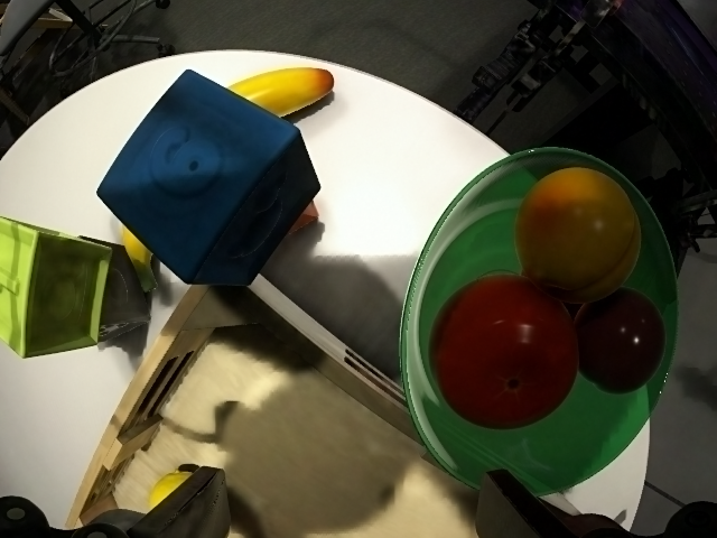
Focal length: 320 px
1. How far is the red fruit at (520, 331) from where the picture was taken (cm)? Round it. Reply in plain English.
From the lens, the red fruit at (520, 331) is about 11 centimetres away.
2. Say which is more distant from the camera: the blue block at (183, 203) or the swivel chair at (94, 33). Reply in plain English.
Given the blue block at (183, 203) and the swivel chair at (94, 33), the farther one from the lens is the swivel chair.
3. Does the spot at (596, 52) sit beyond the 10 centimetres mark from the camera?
Yes.
